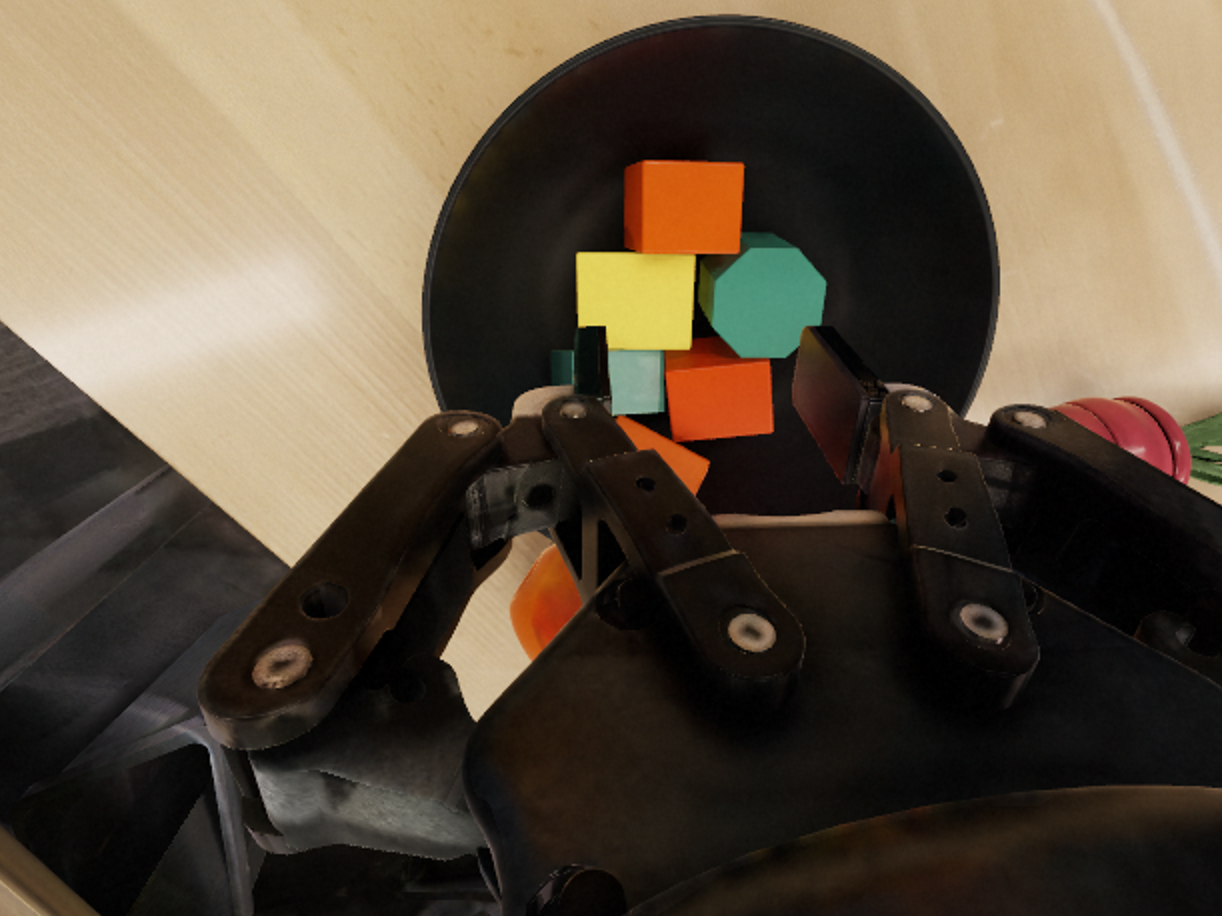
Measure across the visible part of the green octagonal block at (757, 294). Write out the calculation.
True span ≈ 3.7 cm
Opposite edges: (717, 331), (803, 254)
Apparent span = √((803 - 717)² + (331 - 254)²) = 115 px
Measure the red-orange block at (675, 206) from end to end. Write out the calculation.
True span ≈ 4.1 cm
Opposite edges: (624, 206), (741, 206)
Apparent span = 741 - 624 = 117 px
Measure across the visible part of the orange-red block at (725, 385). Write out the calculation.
True span ≈ 3.6 cm
Opposite edges: (668, 392), (771, 381)
Apparent span = √((771 - 668)² + (392 - 381)²) = 104 px
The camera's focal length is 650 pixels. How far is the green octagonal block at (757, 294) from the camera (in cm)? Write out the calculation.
Depth = focal length × true span / apparent span = 650 × 3.7 / 115 = 20.9 cm
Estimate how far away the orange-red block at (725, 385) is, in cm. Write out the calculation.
Depth = focal length × true span / apparent span = 650 × 3.6 / 104 = 22.5 cm
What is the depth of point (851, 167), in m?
0.21
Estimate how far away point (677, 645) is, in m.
0.07
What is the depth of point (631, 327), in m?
0.22
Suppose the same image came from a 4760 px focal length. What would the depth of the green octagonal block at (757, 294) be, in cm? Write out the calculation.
Depth = focal length × true span / apparent span = 4760 × 3.7 / 115 = 153.1 cm
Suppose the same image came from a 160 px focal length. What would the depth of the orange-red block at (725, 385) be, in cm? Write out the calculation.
Depth = focal length × true span / apparent span = 160 × 3.6 / 104 = 5.5 cm
